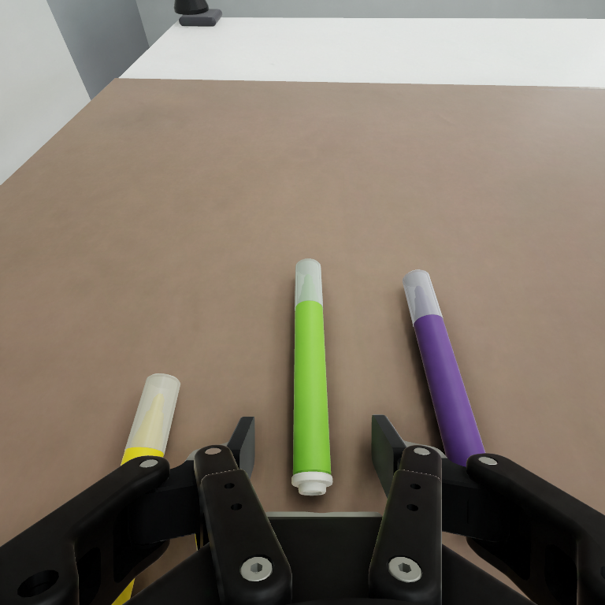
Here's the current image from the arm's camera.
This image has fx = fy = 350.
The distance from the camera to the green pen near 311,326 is 7.2 in.
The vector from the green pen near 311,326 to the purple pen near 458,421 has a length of 3.2 in.
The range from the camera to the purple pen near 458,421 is 6.0 in.
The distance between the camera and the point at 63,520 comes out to 3.1 in.
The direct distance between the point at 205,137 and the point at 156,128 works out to 2.3 in.
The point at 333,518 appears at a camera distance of 3.3 in.
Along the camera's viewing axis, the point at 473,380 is 7.2 in out.
